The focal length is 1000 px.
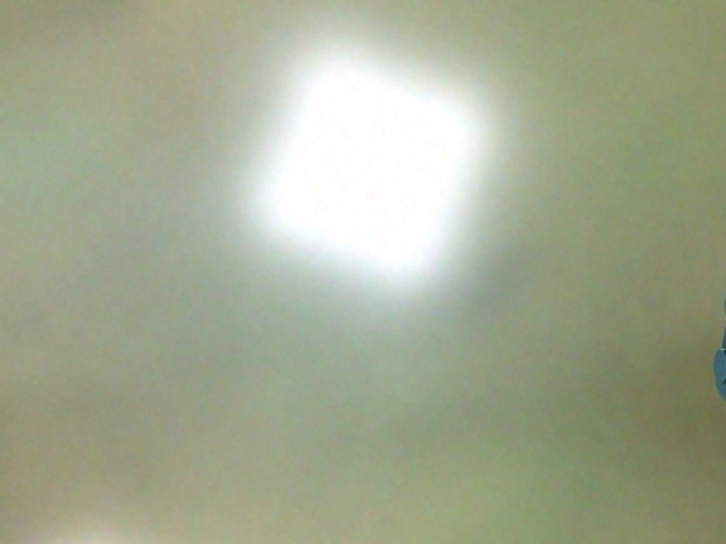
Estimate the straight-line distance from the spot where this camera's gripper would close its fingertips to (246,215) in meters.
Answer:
0.562

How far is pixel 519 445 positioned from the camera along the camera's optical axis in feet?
2.081

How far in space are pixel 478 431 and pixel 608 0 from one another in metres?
0.279

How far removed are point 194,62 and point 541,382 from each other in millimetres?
307

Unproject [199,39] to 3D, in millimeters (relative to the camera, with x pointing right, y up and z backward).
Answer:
(-108, 154, -659)

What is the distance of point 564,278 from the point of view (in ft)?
2.053

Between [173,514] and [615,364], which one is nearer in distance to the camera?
[615,364]

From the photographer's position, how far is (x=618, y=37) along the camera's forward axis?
61.5 cm

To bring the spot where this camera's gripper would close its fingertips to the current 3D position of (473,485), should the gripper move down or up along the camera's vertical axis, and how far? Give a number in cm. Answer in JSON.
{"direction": "down", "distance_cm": 14.0}

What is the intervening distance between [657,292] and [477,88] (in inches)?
6.63

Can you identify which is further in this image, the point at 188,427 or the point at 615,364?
the point at 188,427

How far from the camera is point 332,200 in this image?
64.9cm

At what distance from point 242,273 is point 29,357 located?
16.4 centimetres

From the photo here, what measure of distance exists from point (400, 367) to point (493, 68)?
19.8cm

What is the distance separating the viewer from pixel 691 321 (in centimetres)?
61.4

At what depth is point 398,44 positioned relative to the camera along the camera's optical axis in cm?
63.7

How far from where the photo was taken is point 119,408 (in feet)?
2.228

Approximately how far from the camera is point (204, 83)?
660mm

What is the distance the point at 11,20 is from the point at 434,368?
0.371 m

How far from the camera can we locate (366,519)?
653 millimetres

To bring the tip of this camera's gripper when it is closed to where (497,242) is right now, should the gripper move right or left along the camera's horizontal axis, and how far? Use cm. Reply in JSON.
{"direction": "right", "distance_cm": 9.0}

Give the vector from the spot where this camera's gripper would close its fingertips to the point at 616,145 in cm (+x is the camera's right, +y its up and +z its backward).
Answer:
(16.2, 7.4, -51.5)

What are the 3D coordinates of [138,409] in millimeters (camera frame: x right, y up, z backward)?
(-153, -94, -677)

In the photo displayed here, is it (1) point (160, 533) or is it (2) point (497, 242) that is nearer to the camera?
(2) point (497, 242)

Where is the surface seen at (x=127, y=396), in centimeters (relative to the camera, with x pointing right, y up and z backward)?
(-16.0, -8.4, -67.8)
